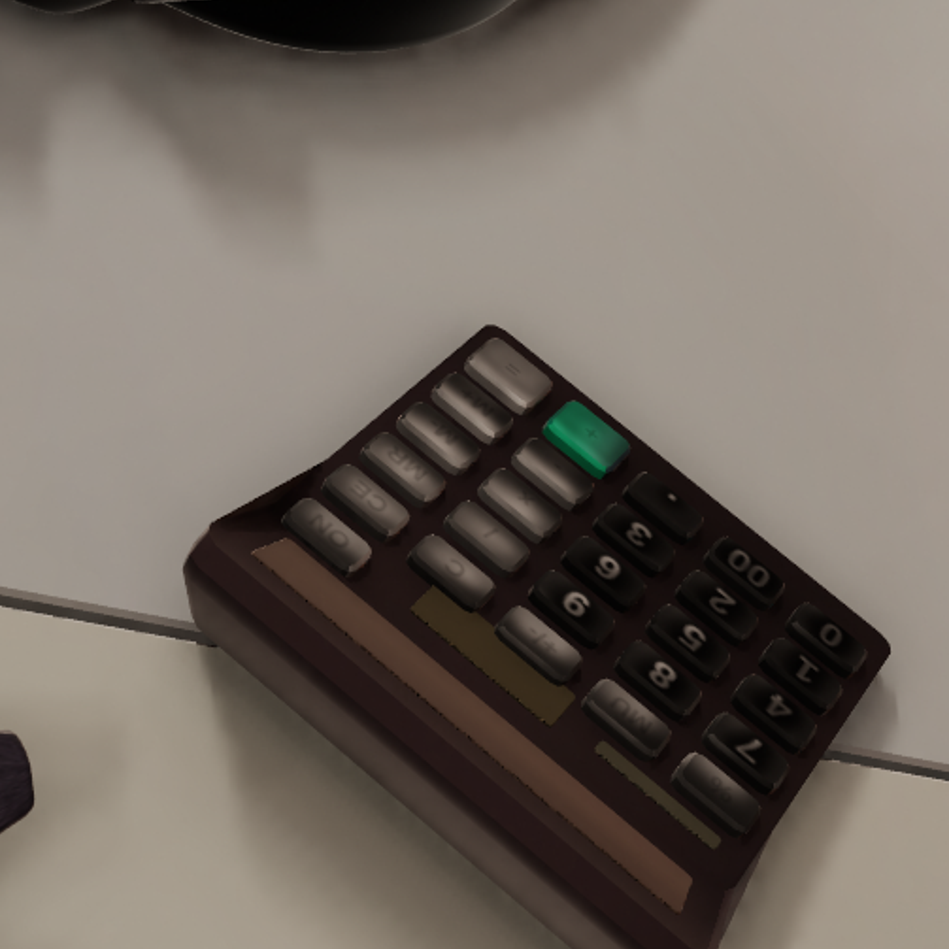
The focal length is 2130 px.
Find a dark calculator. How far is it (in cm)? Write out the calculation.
Location: (489, 614)
Endpoints: (333, 454), (771, 830)
Span in pixels = √((771 − 333)² + (830 − 454)²) = 577 px
True span ≈ 11.4 cm
Distance from the camera = focal length × true span ÷ span in pixels = 2130 × 11.4 ÷ 577 = 42.1 cm
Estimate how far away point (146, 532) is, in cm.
44.4
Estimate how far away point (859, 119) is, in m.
0.590
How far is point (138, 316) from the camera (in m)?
0.475
